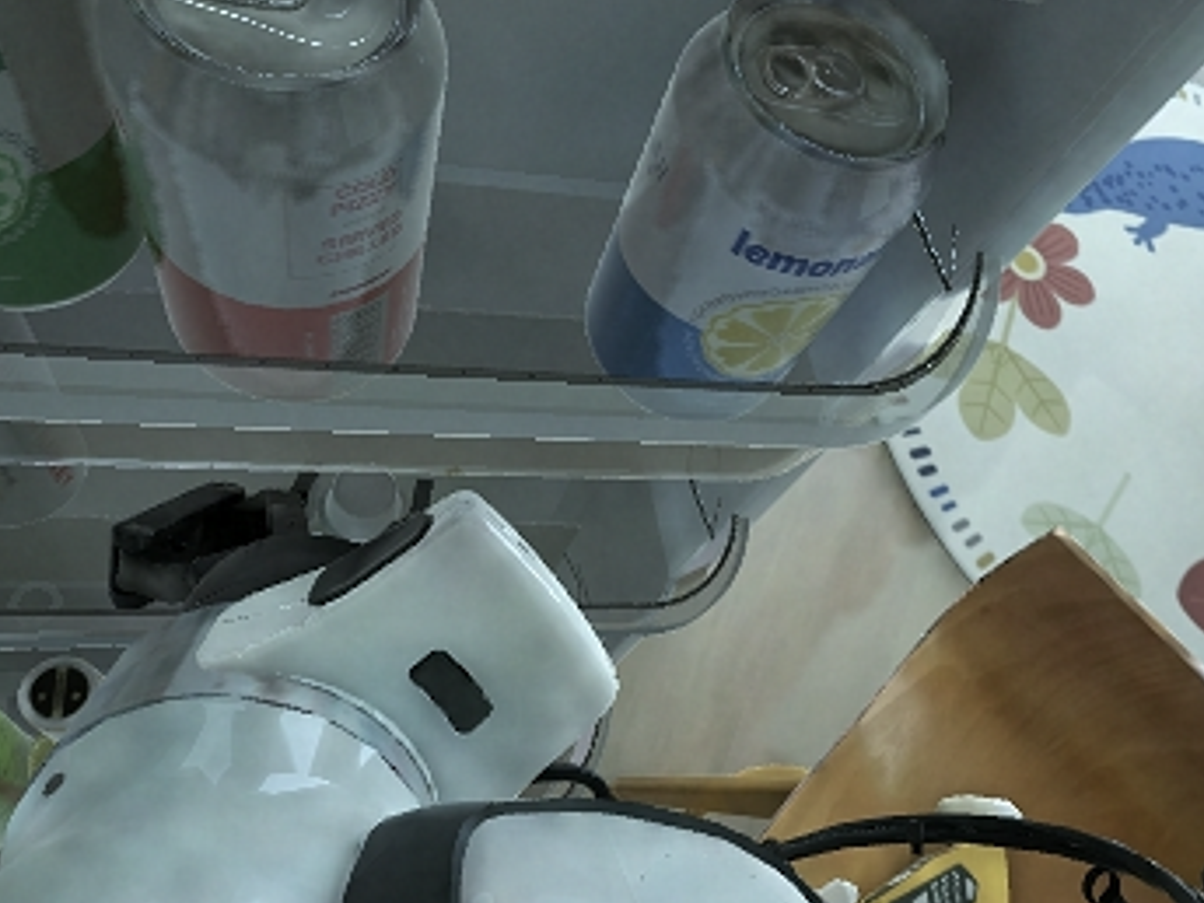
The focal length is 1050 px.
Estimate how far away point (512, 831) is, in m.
0.186
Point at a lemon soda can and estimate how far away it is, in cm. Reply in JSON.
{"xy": [775, 113], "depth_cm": 22.4}
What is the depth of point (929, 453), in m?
1.689
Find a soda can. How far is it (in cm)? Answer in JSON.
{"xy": [285, 124], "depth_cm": 19.1}
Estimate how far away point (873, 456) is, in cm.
166.6
